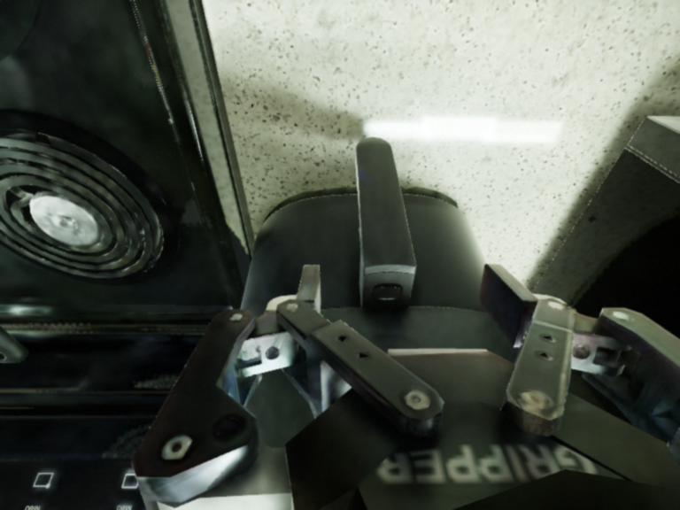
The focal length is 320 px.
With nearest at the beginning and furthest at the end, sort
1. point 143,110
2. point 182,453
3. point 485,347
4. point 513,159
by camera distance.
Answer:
point 182,453 → point 485,347 → point 143,110 → point 513,159

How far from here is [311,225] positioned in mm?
304

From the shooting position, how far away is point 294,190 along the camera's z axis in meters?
0.345

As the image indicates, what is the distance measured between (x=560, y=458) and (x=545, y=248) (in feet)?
1.314

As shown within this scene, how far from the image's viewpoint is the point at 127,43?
0.212m

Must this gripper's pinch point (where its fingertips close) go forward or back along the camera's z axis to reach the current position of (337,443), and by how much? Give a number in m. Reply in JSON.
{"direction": "back", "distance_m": 0.101}

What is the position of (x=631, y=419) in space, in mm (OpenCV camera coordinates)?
(90, 51, 100)

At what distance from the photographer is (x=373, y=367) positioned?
0.261ft

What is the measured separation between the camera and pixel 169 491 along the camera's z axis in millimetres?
62

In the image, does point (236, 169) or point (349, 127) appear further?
point (236, 169)

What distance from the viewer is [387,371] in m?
0.078

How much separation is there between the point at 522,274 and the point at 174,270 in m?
0.431

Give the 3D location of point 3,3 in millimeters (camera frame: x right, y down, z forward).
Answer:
(-200, -149, 193)

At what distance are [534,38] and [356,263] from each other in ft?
0.739

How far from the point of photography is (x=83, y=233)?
0.301 metres

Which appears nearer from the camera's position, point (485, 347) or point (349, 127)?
point (485, 347)

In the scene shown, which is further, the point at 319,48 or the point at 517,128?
the point at 517,128

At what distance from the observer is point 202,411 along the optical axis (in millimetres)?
73

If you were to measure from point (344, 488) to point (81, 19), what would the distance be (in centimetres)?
28.8

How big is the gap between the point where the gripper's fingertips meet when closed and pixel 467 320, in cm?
8.9

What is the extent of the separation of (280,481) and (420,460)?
29mm

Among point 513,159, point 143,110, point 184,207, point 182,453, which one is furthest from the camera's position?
point 513,159

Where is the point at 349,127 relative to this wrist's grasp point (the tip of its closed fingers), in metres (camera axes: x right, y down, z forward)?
(-0.021, -0.128, 0.129)

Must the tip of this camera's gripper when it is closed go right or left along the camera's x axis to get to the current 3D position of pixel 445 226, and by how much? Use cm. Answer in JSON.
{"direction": "right", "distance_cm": 7.1}

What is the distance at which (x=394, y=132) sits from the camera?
0.304 m

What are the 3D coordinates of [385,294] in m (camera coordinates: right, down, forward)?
(0.031, 0.027, 0.220)

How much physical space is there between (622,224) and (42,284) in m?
0.595
